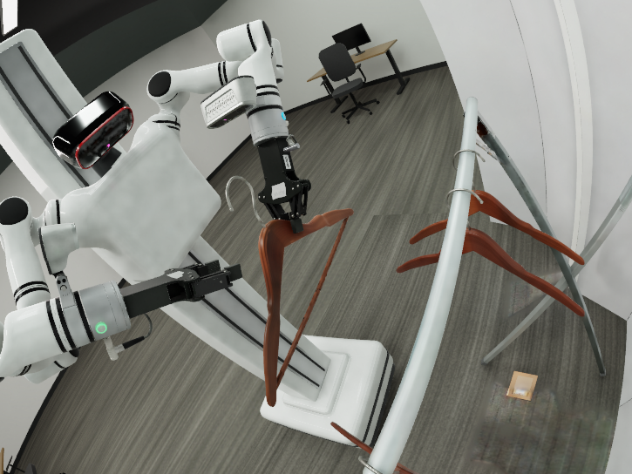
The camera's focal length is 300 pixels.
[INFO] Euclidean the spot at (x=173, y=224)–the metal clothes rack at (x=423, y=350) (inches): 20.9
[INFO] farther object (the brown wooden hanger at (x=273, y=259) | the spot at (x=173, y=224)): spot at (x=173, y=224)
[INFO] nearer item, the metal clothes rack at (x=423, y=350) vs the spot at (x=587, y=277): metal clothes rack at (x=423, y=350)
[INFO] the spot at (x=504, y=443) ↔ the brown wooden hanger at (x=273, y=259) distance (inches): 51.9
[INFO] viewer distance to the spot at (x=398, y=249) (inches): 81.8
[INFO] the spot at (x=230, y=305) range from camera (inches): 35.5
